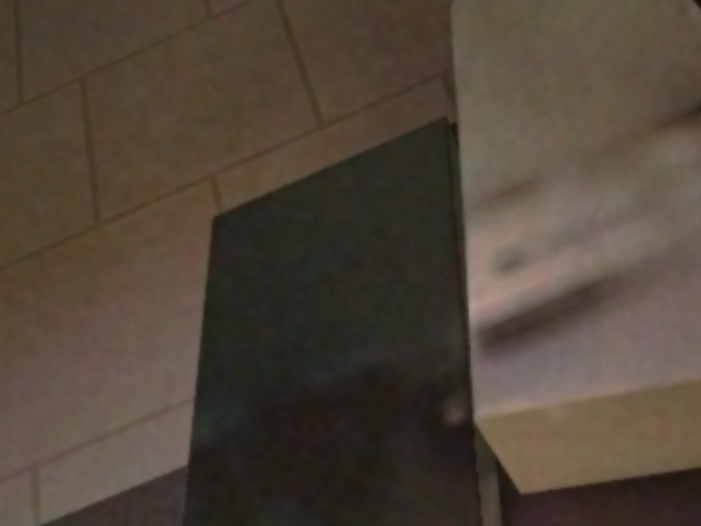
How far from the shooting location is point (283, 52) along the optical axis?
3.566 feet

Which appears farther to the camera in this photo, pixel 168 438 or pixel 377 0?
pixel 377 0

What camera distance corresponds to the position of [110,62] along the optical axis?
3.954 ft

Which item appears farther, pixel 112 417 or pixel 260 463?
pixel 112 417

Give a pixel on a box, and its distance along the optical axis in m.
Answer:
[319, 461], 0.192 m

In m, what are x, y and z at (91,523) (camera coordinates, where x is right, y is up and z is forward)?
(-0.286, -0.290, 0.822)

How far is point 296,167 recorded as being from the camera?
0.973 meters

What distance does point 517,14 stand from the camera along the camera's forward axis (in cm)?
18.4

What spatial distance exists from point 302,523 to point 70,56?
122.5cm

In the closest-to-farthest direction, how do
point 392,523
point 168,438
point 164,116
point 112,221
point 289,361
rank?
point 392,523
point 289,361
point 168,438
point 112,221
point 164,116

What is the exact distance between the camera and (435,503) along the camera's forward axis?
0.582ft

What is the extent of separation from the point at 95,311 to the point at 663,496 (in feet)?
2.884

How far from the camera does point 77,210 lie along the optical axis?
3.504 feet

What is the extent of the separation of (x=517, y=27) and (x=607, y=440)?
105 millimetres

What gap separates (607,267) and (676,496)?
92mm

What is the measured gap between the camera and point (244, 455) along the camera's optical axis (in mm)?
200

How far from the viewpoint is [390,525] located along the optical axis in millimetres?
179

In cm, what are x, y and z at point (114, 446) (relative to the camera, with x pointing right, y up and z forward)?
(-27.4, -21.5, 86.4)
